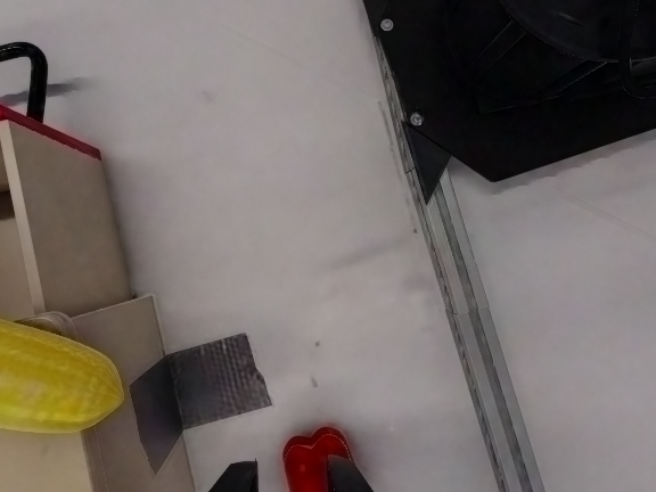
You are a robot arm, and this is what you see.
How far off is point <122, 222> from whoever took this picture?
9.8 in
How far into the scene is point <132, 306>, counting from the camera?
8.5 in
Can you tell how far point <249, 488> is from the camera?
5.6 in
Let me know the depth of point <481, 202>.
10.6 in
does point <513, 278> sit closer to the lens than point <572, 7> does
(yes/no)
no
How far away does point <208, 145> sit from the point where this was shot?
10.0 in
